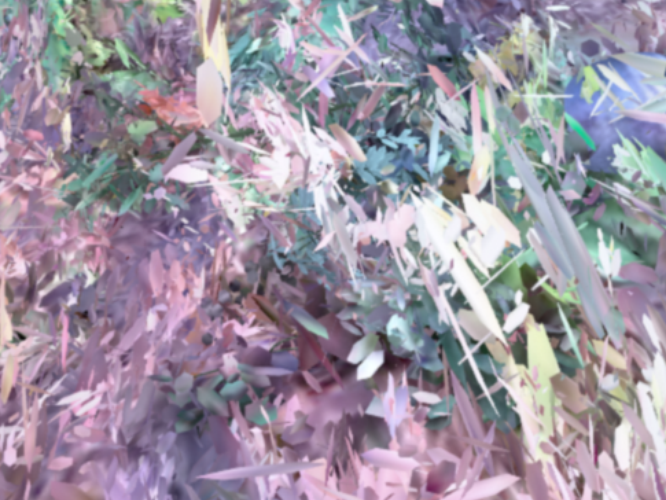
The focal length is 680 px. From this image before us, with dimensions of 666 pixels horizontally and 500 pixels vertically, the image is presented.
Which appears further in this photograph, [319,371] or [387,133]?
[387,133]

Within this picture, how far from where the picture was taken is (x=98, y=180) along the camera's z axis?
1.185 ft

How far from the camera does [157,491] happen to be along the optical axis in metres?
0.276

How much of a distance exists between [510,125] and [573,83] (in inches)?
9.24

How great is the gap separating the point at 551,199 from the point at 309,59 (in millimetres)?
297

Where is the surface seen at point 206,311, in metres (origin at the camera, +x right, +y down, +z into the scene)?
(-0.056, 0.027, 0.312)

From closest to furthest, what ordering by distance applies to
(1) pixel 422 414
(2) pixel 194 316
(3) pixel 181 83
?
(1) pixel 422 414, (2) pixel 194 316, (3) pixel 181 83

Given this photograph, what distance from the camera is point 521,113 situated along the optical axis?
11.54 inches

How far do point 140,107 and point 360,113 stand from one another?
14.1 centimetres

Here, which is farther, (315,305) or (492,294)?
(315,305)

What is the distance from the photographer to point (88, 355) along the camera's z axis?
0.993 feet

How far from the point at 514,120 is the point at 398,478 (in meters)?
0.139

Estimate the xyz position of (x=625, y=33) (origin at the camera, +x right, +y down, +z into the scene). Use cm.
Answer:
(19.3, -14.3, 43.2)

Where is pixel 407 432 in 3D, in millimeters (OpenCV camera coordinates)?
(29, 71, 269)

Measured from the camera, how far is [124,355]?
0.331 meters

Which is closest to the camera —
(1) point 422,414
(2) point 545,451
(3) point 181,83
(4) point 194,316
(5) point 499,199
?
(1) point 422,414

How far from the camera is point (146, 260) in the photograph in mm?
347

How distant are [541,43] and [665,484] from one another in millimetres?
292

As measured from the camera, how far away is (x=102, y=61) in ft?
1.619

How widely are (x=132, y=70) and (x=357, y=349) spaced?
31.8 centimetres

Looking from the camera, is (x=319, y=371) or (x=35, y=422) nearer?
(x=35, y=422)

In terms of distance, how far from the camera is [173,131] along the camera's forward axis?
0.394 m

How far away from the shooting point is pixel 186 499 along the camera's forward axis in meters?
0.273
